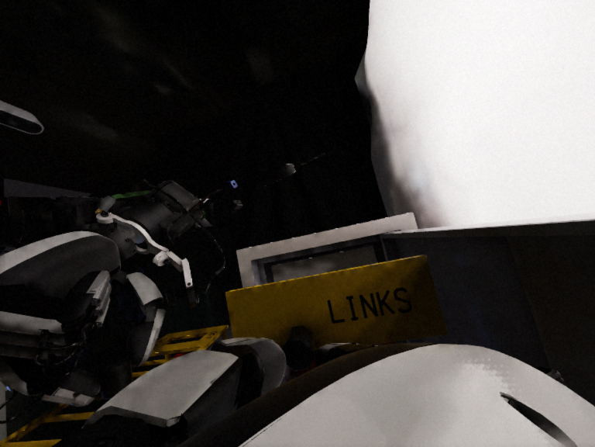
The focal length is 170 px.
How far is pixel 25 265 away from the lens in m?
0.142

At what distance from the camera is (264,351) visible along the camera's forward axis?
9.8 centimetres

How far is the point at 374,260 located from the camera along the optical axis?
257 millimetres

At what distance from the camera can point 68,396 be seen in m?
0.146

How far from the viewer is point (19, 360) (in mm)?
148

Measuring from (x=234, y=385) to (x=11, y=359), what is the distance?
0.789 ft

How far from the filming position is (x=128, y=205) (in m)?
0.264

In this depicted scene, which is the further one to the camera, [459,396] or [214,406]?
[214,406]

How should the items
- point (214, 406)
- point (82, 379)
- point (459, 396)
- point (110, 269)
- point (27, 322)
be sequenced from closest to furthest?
point (459, 396)
point (214, 406)
point (27, 322)
point (82, 379)
point (110, 269)

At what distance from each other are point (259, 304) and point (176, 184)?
28.5cm

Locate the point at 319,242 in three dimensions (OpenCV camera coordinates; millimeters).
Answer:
(30, 26, 237)

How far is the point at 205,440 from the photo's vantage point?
0.024 meters

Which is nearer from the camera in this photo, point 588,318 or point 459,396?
point 459,396

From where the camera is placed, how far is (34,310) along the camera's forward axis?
13.2 cm

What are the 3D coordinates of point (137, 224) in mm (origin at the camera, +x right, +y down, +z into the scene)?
(-215, 2, 231)

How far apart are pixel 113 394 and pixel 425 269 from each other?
296 millimetres

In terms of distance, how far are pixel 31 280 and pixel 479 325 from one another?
35.9 centimetres
